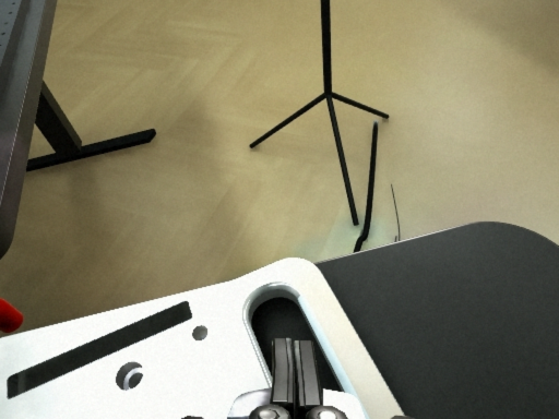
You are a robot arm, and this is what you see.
how far is the black stand located at (324, 26) from the spot at pixel (263, 69) in real life
Write numbers in words.
seven hundred seventy millimetres
Could you work out the distance between the spot at pixel (451, 276) and the spot at pixel (289, 299)? Write numbers in words.
ninety-four millimetres
Tell me if the black stand located at (324, 26) is beyond 1800 millimetres from the camera. (Y/N)
N
